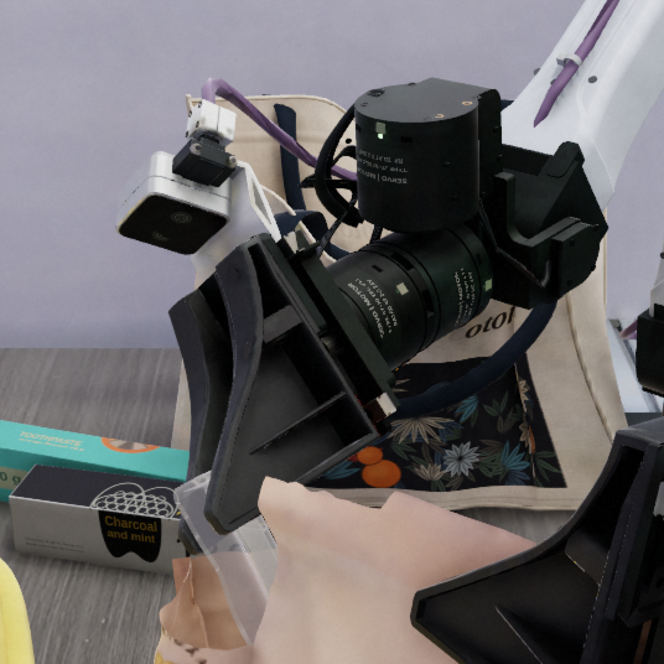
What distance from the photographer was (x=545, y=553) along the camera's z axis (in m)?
0.374

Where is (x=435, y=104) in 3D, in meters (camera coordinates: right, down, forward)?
(0.046, -0.102, 0.610)

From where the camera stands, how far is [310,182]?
2.100 feet

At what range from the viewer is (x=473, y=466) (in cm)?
98.2

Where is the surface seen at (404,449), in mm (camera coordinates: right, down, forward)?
(52, 85, 970)

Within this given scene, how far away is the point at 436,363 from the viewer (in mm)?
937

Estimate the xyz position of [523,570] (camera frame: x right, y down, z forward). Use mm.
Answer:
(56, 71, 396)

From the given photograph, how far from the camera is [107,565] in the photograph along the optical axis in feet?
3.006

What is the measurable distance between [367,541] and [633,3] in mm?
380

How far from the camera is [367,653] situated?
0.472 metres

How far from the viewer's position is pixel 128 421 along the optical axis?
1106 mm

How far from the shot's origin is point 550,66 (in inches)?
28.43

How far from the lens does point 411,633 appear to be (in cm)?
45.7
